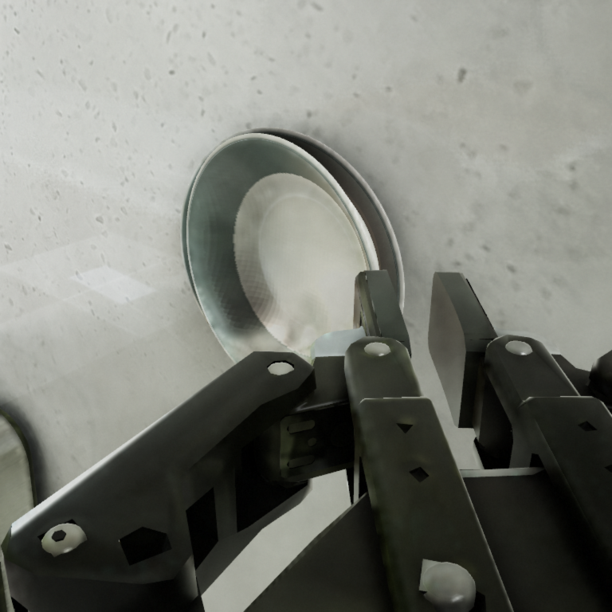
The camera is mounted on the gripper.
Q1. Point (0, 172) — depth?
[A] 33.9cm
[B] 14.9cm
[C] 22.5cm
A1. [A] 33.9cm

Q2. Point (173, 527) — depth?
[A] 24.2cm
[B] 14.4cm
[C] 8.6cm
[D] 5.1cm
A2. [C] 8.6cm

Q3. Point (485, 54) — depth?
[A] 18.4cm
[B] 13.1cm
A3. [A] 18.4cm

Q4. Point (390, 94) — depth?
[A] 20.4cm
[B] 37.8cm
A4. [A] 20.4cm

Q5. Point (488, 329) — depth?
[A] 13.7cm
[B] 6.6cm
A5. [A] 13.7cm

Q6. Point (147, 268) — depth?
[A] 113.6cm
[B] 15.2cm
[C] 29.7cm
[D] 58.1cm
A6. [C] 29.7cm

